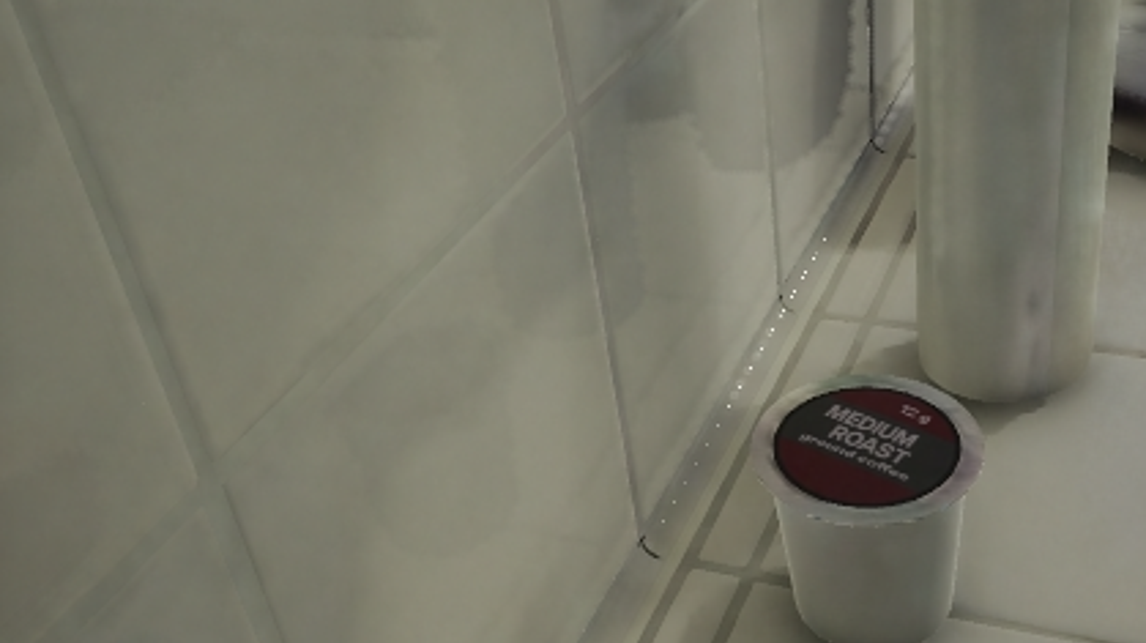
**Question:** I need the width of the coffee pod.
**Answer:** Around 0.043 meters, I'd say.

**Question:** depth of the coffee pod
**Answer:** Approximately 0.264 meters.

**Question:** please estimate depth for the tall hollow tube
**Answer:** I'd estimate 0.328 meters.

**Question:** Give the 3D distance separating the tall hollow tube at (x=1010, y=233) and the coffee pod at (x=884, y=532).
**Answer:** About 0.099 meters apart.

